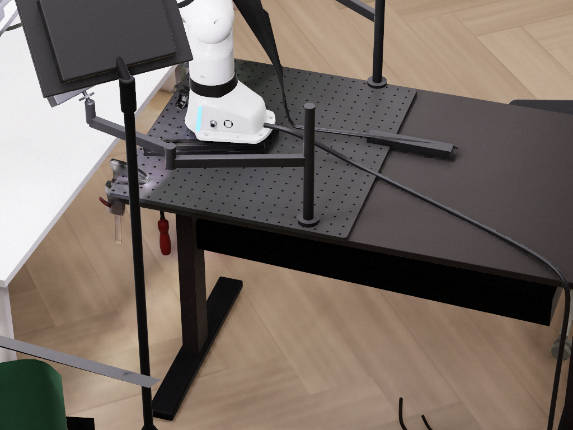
Q: Along the viewing direction, how far away is the surface at <136, 15>? Tell me briefly.
A: 3.76 metres or so.
Q: Find the depth of the surface at <419, 405>. Answer in a sentence.
A: I'd say 4.84 metres.
Q: What is the depth separation between the surface at <6, 14> and the surface at <100, 299>, the farther of the two? Answer in a sentence.
A: It's 1.09 metres deeper.
Q: Let me know the depth of the surface at <161, 248>. Answer in a sentence.
A: The depth is 4.45 metres.
Q: Find out if the surface at <349, 420> is farther than 3.4 metres from the camera
Yes or no?
A: Yes
Q: Does the surface at <12, 303> lie beyond 8.2 metres of the camera? Yes or no?
A: No
